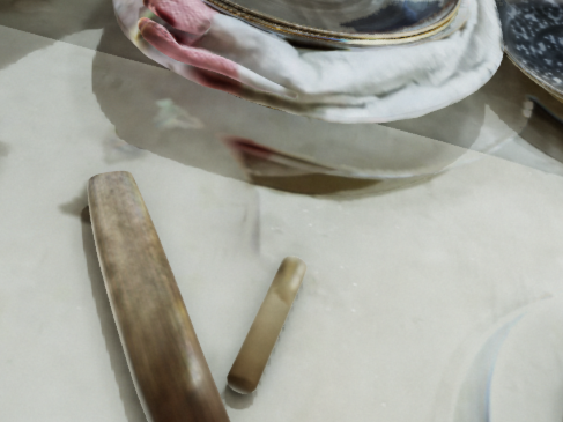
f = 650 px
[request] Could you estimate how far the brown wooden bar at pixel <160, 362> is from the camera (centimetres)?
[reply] 39.4
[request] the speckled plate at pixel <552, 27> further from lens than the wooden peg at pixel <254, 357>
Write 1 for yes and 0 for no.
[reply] 1
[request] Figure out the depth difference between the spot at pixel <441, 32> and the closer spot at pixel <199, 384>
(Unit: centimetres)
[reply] 23.4
